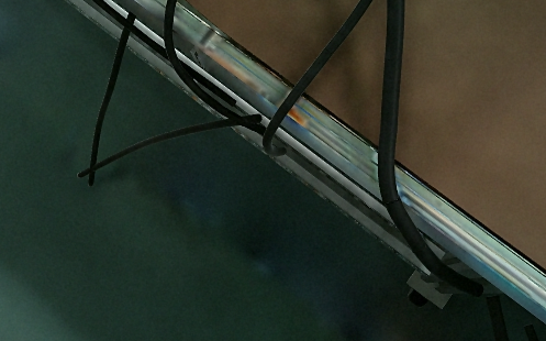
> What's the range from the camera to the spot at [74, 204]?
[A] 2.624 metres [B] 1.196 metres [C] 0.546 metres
B
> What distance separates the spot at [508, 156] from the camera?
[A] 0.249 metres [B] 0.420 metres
B
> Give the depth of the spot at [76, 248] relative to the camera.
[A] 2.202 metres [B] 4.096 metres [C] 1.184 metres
C
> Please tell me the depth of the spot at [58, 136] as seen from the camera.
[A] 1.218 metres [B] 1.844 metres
A
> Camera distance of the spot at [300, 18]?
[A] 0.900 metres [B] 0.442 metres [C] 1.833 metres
B
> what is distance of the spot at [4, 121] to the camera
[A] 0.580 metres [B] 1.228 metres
B
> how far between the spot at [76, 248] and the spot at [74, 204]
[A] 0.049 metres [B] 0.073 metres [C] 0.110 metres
B
